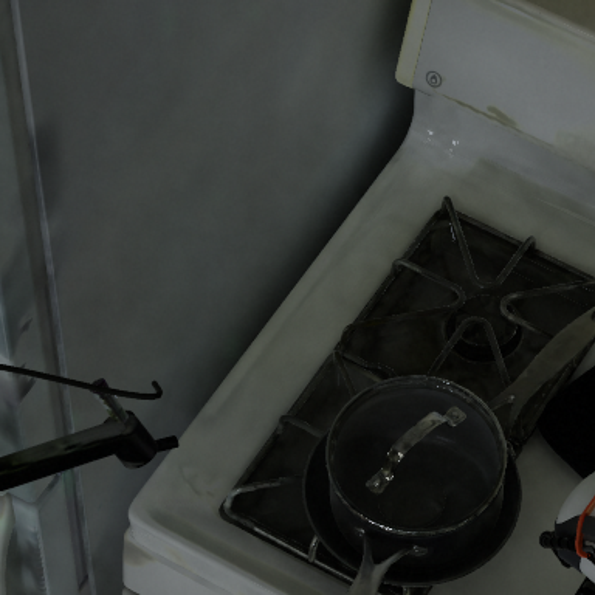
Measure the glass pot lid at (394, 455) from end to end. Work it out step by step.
Actual size ≈ 16.9 cm
Opposite edges: (325, 455), (506, 455)
Size in pixels = 506 - 325 = 181 px
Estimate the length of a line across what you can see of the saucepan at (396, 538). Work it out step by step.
Actual size ≈ 13.3 cm
Opposite edges: (345, 538), (488, 538)
Size in pixels = 488 - 345 = 143 px
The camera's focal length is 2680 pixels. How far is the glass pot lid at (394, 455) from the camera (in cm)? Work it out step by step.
Distance = focal length × actual size / size in pixels = 2680 × 16.9 / 181 = 250.2 cm
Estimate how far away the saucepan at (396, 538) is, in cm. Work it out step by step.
Distance = focal length × actual size / size in pixels = 2680 × 13.3 / 143 = 249.3 cm
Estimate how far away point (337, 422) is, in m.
2.506
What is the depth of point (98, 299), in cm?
238.4
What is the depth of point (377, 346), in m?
2.754
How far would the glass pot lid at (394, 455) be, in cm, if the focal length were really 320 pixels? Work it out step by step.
Distance = focal length × actual size / size in pixels = 320 × 16.9 / 181 = 29.9 cm
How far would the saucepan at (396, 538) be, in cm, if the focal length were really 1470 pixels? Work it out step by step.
Distance = focal length × actual size / size in pixels = 1470 × 13.3 / 143 = 136.7 cm
